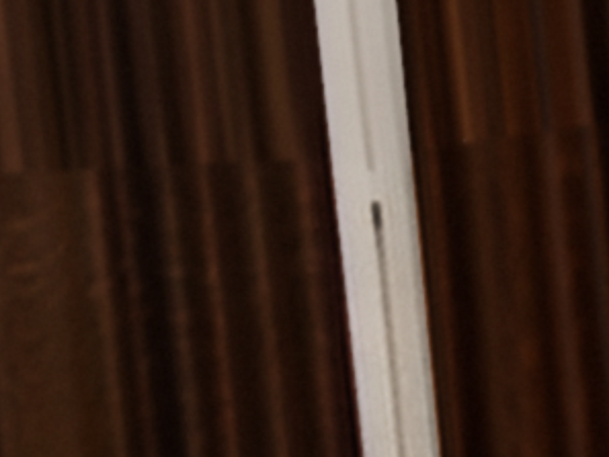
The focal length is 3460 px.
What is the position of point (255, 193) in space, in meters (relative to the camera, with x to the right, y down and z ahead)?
(-0.029, -0.021, 2.074)

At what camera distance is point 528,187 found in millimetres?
1983

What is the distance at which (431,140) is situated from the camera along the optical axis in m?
2.040

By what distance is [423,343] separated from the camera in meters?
2.055

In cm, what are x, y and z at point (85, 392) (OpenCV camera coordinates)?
(-13.1, 9.8, 206.9)

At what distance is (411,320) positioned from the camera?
2056 mm

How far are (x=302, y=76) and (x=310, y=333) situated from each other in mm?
154

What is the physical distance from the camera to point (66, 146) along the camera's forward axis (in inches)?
80.91

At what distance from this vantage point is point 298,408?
2085 millimetres

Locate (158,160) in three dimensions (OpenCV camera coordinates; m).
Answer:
(-0.087, -0.040, 2.065)

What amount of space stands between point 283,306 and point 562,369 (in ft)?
0.626

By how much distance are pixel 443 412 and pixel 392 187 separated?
139 millimetres

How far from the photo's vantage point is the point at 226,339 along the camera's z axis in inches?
81.60

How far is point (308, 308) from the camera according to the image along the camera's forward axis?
2.080 metres

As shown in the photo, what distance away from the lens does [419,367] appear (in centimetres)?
205.7

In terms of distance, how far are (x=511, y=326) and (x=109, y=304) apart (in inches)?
9.57
